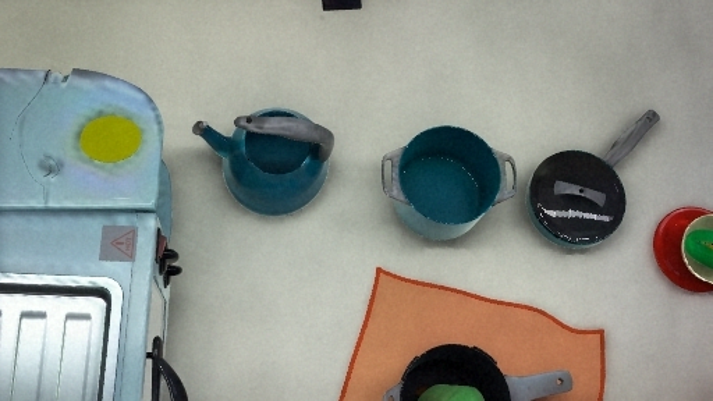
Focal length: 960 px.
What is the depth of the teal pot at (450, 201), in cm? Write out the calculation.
Physical size ≈ 12.9 cm
Opposite edges: (396, 210), (495, 150)
Size in the image = √((495 − 396)² + (210 − 150)²) = 116 px
Depth = focal length × physical size / size in the image = 960 × 12.9 / 116 = 106.8 cm
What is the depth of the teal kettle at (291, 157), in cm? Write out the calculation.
Physical size ≈ 12.9 cm
Opposite edges: (222, 171), (332, 150)
Size in the image = √((332 − 222)² + (171 − 150)²) = 112 px
Depth = focal length × physical size / size in the image = 960 × 12.9 / 112 = 110.6 cm
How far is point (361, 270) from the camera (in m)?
1.09
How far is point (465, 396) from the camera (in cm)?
98.4
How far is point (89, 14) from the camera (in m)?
1.15
